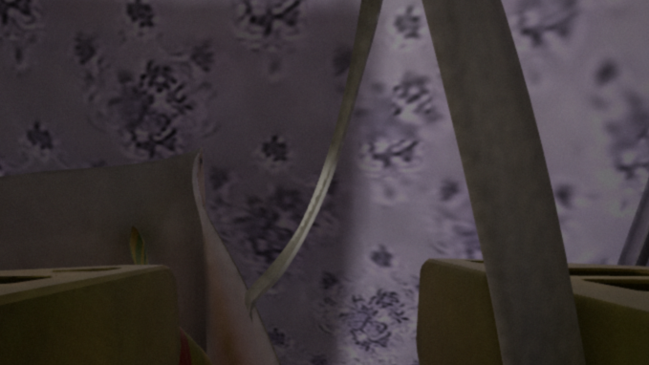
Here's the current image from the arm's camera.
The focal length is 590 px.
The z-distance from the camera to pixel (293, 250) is 12 cm.
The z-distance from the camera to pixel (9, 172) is 30 cm.
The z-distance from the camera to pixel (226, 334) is 16 cm.
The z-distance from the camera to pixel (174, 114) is 28 cm.
